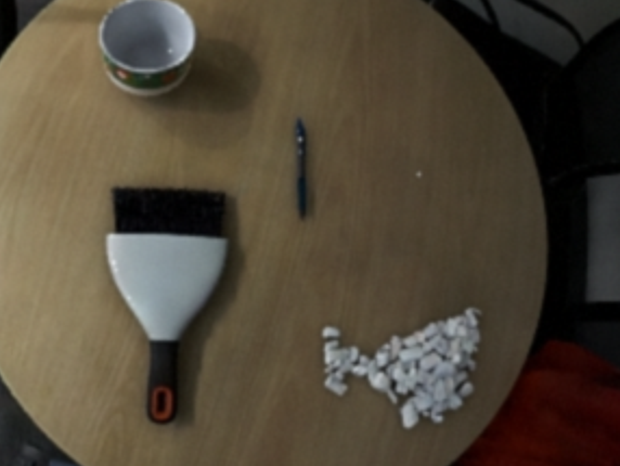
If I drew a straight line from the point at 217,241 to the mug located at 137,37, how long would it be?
31.0 centimeters
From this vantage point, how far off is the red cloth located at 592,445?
59.4 centimeters
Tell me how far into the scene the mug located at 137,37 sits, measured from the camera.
60.8 centimeters
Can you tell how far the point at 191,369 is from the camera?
55.4 centimeters
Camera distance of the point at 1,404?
104.0 centimeters
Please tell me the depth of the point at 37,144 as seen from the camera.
54.7 centimeters
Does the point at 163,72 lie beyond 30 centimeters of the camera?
yes
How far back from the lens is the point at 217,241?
57.3 centimeters
